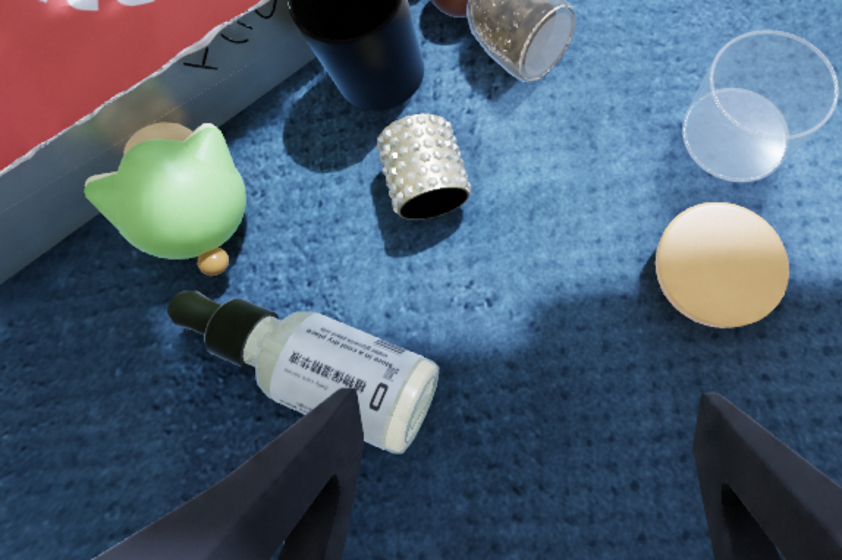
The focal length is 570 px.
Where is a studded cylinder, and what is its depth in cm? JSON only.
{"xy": [436, 156], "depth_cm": 17.9}
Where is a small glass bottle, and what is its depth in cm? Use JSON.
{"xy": [313, 354], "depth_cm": 15.9}
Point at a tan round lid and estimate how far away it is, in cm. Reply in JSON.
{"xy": [718, 269], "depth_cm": 17.3}
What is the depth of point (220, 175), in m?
0.179
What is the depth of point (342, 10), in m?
0.204
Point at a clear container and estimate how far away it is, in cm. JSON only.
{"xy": [742, 100], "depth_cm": 20.5}
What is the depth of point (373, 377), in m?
0.156
